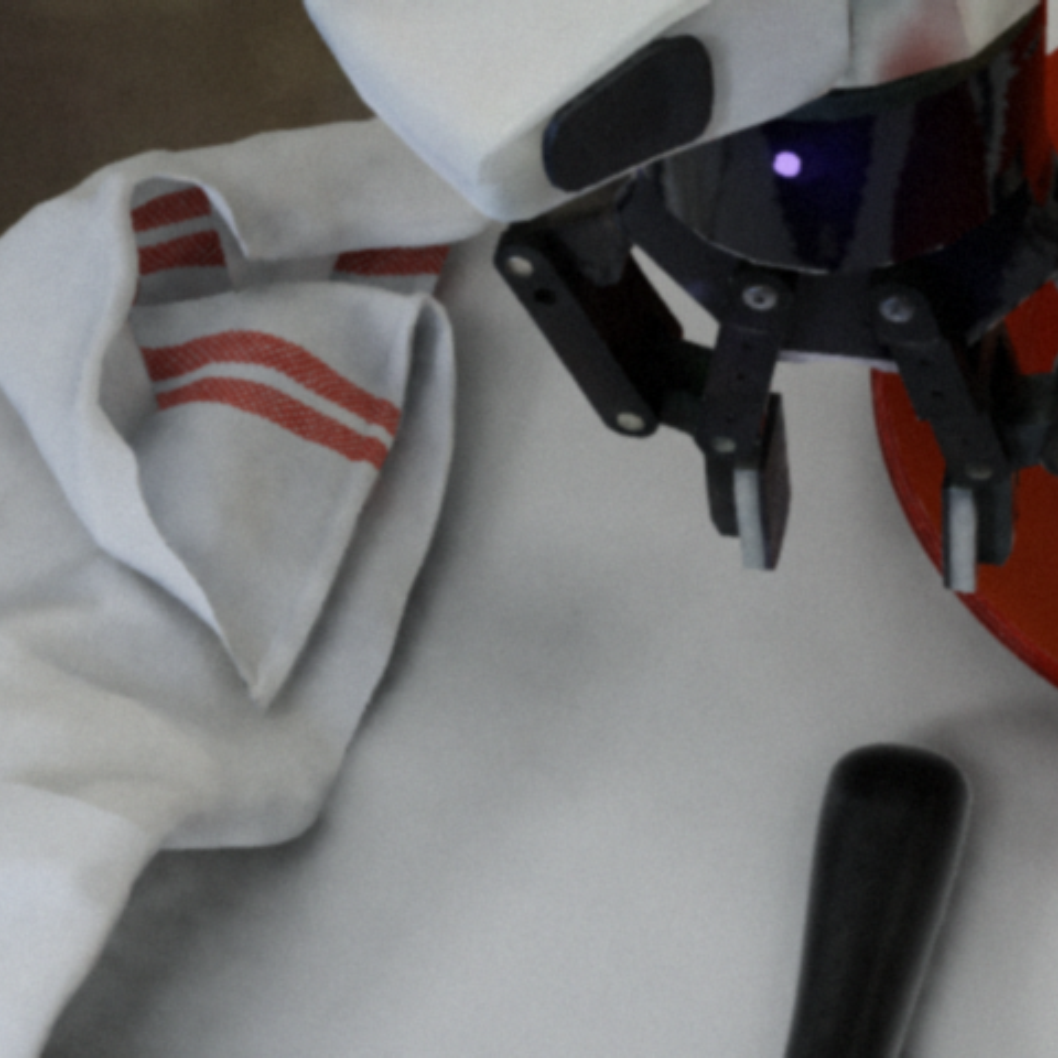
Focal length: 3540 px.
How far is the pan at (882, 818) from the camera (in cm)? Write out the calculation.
True size ~ 3.1 cm
Edge pixels: (806, 893), (943, 916)
Size in the image = sqrt((943 - 806)**2 + (916 - 893)**2) = 139 px
Depth = focal length * true size / size in the image = 3540 * 3.1 / 139 = 78.9 cm
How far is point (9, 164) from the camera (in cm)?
201.2
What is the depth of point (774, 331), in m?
0.665
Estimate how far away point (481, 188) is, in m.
0.556
